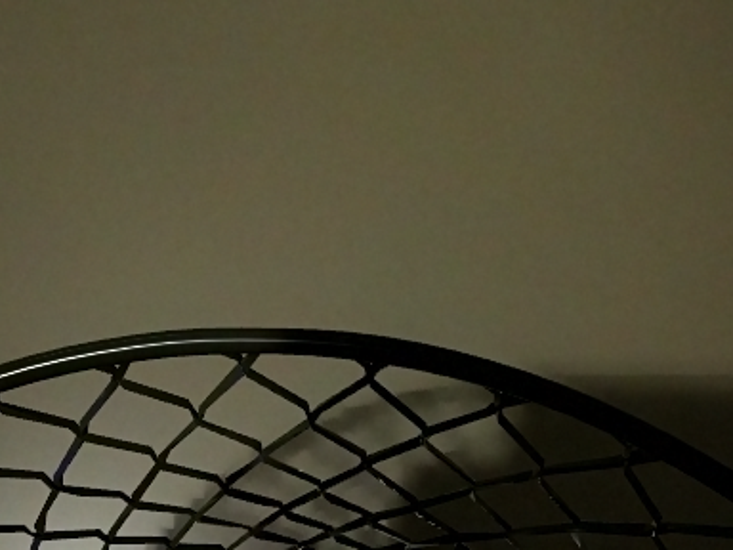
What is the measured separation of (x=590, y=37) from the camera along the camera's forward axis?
22.3 cm

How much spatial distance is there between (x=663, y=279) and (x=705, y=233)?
0.016 meters

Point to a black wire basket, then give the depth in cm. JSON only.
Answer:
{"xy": [264, 340], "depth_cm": 8.8}

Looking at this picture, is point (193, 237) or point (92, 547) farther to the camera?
point (193, 237)

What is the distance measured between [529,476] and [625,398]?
104 millimetres

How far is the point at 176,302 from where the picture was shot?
0.660 feet

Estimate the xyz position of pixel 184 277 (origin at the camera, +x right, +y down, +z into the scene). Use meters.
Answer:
(-0.043, 0.001, 0.203)

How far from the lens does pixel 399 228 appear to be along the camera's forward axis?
207 mm

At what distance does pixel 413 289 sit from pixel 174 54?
0.087 meters

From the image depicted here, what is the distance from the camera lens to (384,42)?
0.223 metres

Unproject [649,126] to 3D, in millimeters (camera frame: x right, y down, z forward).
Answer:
(71, -37, 215)

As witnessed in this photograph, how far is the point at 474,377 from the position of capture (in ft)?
0.283

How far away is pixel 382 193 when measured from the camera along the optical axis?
0.209m

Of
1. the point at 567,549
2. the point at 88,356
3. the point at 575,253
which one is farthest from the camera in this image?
the point at 575,253

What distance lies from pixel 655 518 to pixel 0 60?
19.8 cm

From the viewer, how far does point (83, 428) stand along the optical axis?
0.317 ft

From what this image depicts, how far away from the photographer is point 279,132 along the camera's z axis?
0.215m

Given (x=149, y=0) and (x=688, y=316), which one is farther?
(x=149, y=0)
